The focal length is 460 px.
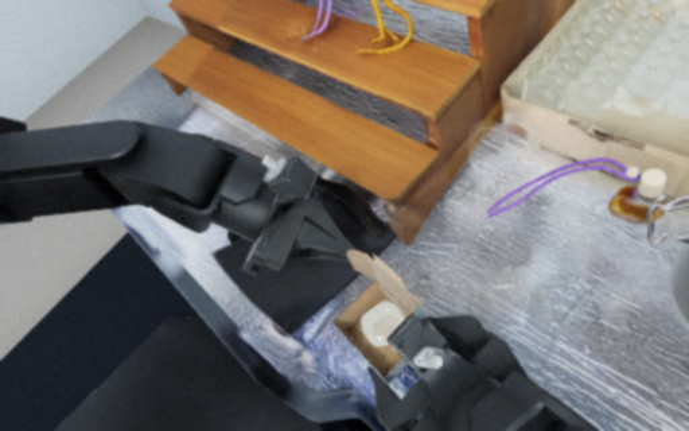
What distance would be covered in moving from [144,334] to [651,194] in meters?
0.926

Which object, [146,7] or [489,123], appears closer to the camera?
[489,123]

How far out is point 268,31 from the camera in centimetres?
55.3

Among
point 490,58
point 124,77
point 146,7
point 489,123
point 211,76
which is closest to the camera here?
point 490,58

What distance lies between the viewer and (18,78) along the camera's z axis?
1.454m

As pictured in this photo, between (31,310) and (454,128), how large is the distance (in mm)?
1096

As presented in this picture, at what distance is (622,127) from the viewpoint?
0.479 metres

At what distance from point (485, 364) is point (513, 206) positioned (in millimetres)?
187

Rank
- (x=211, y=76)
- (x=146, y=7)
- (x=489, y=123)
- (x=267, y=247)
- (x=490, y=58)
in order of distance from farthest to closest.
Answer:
(x=146, y=7), (x=211, y=76), (x=489, y=123), (x=490, y=58), (x=267, y=247)

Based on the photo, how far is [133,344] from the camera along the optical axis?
95.3cm

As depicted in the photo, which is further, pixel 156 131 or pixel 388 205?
pixel 388 205

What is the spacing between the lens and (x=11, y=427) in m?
0.928

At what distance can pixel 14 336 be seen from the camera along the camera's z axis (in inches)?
41.48

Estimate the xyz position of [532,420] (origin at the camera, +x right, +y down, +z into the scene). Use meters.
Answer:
(0.116, 0.127, 0.283)

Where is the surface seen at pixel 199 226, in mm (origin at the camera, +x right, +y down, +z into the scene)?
(-131, 10, 414)

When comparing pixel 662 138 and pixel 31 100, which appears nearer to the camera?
pixel 662 138

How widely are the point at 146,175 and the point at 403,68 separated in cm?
26.3

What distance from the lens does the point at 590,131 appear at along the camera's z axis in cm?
43.0

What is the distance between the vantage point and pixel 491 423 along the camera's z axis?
0.933 feet

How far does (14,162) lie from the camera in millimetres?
395

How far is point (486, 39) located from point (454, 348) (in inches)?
11.16

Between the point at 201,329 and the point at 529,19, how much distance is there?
0.564 meters

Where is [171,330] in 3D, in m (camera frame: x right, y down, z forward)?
(-0.250, 0.166, 0.661)
